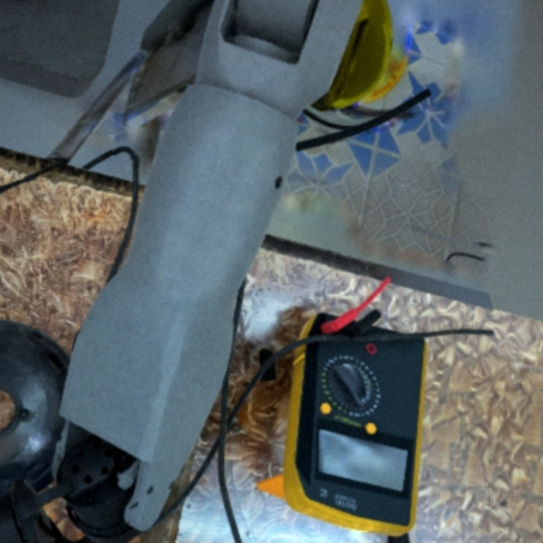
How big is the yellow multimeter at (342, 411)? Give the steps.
Real size ≈ 17.7 cm
Endpoints: (334, 524), (347, 341)
Size in pixels = √((347 - 334)² + (524 - 341)²) = 183 px
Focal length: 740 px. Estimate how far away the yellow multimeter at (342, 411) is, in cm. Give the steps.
Distance = focal length · real size / size in pixels = 740 · 17.7 / 183 = 71.6 cm
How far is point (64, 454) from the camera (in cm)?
57.7
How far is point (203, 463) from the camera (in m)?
0.731
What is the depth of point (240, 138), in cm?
53.8
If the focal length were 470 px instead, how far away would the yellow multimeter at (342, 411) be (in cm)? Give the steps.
Distance = focal length · real size / size in pixels = 470 · 17.7 / 183 = 45.5 cm
